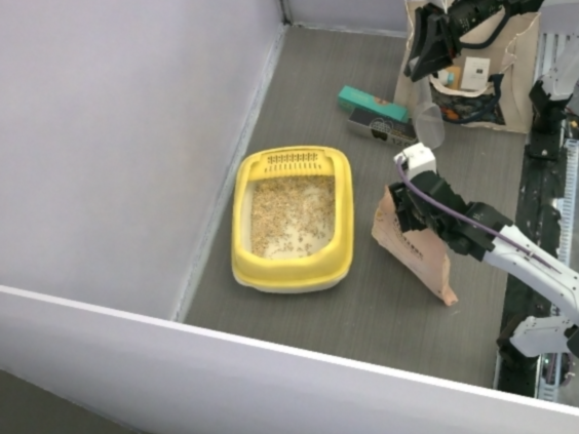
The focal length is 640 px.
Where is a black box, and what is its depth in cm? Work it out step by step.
Pixel: (371, 120)
Edges: (379, 140), (387, 117)
Apparent size = √((387 − 379)² + (140 − 117)²) = 24 px
Actual size ≈ 6.4 cm
Depth = focal length × actual size / apparent size = 640 × 6.4 / 24 = 170.7 cm
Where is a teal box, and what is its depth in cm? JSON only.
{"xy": [350, 94], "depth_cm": 168.8}
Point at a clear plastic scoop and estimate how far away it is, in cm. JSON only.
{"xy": [428, 126], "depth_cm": 133.1}
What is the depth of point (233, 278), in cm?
154.0
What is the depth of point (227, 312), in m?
1.502
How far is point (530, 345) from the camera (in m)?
1.190
